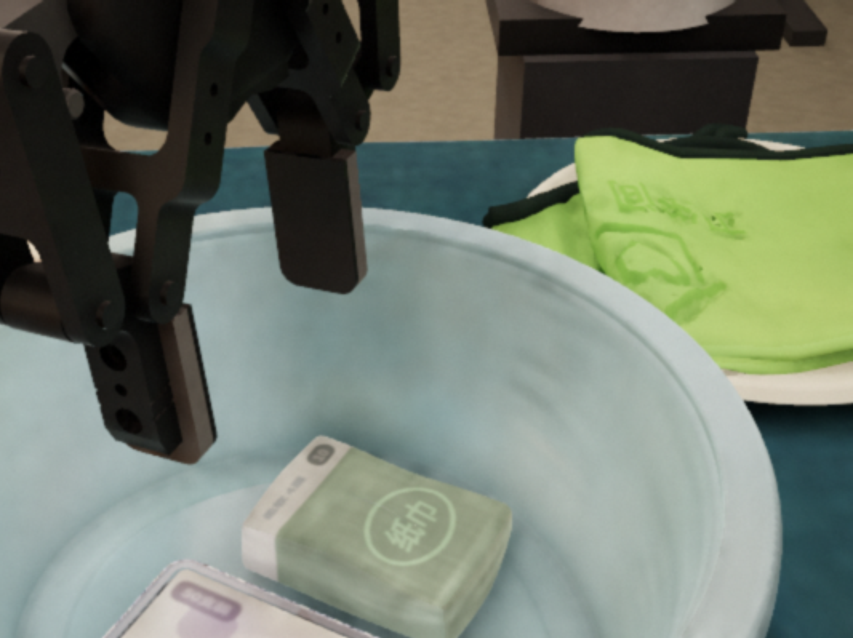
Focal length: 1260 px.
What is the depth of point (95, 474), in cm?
44.1
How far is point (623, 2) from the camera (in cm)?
74.2
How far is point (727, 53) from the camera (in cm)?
76.3
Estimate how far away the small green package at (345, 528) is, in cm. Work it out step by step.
Actual size ≈ 8.1 cm
Endpoints: (261, 497), (492, 583)
Apparent size = sqrt((492 - 261)^2 + (583 - 497)^2) = 246 px
Distance = focal length * actual size / apparent size = 1260 * 8.1 / 246 = 41.5 cm
